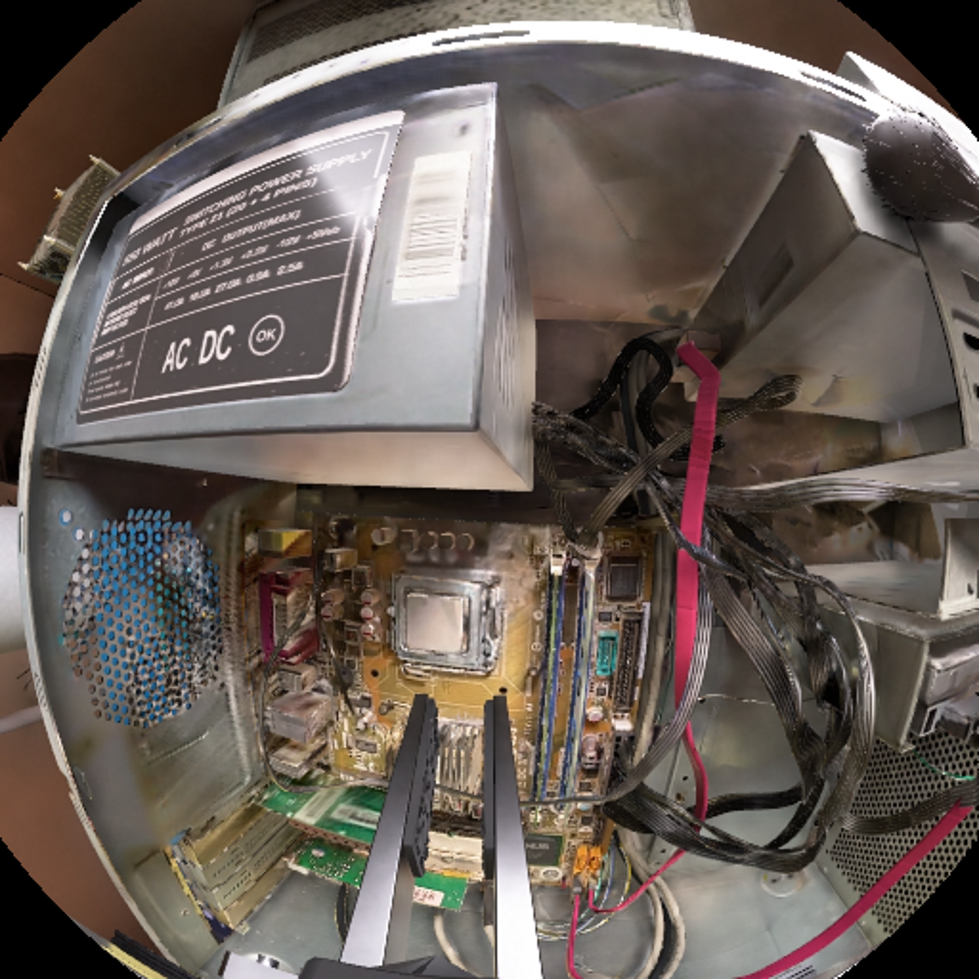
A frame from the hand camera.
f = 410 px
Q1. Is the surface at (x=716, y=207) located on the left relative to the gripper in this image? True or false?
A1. false

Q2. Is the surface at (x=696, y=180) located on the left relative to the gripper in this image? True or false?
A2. false

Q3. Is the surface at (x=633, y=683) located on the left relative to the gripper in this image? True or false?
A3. false

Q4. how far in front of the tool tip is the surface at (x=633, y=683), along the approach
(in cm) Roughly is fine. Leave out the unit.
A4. 5

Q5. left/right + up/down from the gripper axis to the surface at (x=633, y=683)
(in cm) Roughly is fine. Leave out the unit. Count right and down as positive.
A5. (8, 4)

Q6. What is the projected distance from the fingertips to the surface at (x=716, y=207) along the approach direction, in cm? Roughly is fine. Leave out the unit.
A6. 3

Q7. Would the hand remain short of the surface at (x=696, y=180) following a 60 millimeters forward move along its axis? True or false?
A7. false

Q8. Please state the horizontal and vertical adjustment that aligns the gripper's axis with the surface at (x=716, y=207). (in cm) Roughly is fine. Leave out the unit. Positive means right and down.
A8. (9, -17)

